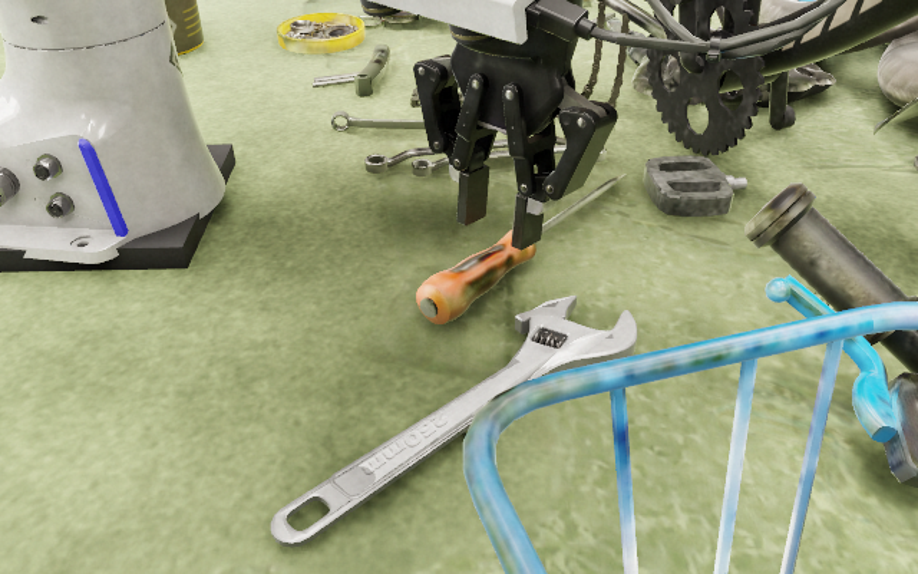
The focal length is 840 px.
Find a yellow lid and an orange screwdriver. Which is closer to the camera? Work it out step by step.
Yellow lid: pixel (336, 43), depth ~ 97.1 cm
Orange screwdriver: pixel (472, 276), depth ~ 54.9 cm
Comparison: 54.9 < 97.1
Answer: orange screwdriver
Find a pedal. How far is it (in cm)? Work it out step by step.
Location: (680, 188)
Edges: (644, 185), (747, 185)
Apparent size = 747 - 644 = 103 px
True size ~ 8.2 cm
Distance from the camera = focal length * true size / apparent size = 840 * 8.2 / 103 = 66.9 cm
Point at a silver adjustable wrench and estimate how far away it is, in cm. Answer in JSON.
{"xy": [547, 327], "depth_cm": 52.3}
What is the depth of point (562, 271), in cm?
59.8
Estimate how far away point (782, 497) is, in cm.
42.7
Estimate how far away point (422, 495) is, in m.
0.43
